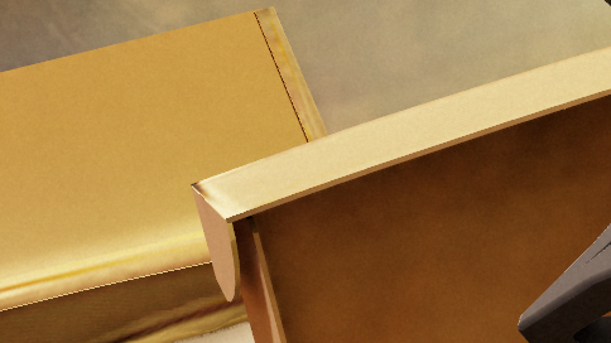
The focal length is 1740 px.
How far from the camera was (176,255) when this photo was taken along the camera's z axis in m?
0.626

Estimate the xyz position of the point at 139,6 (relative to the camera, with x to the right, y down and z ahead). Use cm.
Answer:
(-7.5, -7.5, 78.7)

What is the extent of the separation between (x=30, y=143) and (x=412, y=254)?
0.738 feet

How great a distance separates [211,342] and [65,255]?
0.203 ft

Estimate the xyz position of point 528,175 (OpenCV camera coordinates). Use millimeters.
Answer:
(64, 1, 498)

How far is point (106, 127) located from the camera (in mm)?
674

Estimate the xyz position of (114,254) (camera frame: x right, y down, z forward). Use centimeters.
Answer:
(-6.9, 3.0, 62.6)

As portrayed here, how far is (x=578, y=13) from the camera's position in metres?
0.749

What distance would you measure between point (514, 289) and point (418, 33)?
26.4 centimetres

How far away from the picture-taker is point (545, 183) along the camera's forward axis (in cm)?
50.0

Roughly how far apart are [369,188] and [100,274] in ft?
0.539

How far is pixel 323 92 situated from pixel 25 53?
140 mm

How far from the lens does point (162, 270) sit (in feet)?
2.036

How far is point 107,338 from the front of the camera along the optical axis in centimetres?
62.9

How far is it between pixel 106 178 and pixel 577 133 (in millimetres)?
218

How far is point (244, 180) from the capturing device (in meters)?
0.463

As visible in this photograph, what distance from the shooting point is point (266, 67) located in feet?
2.277

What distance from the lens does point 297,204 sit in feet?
1.583
